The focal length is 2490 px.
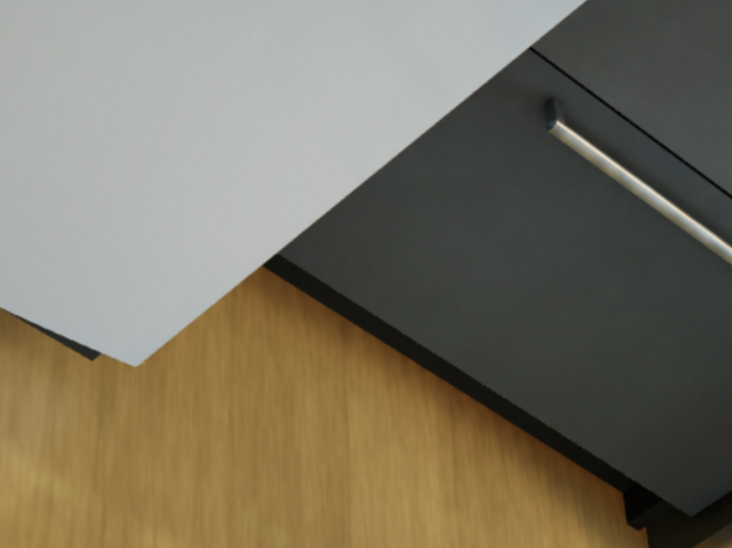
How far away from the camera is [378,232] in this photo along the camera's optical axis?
220.7 cm

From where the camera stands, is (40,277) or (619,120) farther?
(619,120)

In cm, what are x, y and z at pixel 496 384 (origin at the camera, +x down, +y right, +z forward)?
(10.5, 12.3, 234.9)

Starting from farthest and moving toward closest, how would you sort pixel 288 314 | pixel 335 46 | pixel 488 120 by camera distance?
pixel 288 314, pixel 488 120, pixel 335 46

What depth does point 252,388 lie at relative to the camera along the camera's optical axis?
2201 millimetres

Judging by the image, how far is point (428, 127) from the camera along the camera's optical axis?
184.1cm

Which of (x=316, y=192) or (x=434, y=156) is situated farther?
(x=434, y=156)

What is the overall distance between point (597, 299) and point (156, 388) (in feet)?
1.415

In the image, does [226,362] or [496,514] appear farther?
[496,514]

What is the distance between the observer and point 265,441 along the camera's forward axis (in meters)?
2.170

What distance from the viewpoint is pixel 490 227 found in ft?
7.244

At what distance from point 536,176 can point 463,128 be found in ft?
0.284

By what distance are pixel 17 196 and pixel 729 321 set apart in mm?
755

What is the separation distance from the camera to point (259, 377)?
221.8 centimetres

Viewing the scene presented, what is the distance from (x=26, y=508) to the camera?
1899 millimetres

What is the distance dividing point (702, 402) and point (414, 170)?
41.4cm

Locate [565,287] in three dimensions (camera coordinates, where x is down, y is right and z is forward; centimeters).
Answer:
(1.2, 18.2, 226.2)

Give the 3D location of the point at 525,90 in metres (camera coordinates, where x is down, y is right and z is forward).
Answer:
(-0.155, 0.135, 2.098)

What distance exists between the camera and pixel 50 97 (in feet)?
5.818

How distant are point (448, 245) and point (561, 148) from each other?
0.148 metres

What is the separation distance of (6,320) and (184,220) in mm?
212

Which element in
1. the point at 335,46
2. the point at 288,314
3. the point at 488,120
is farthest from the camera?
the point at 288,314

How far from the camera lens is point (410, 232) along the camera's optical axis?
2208 mm
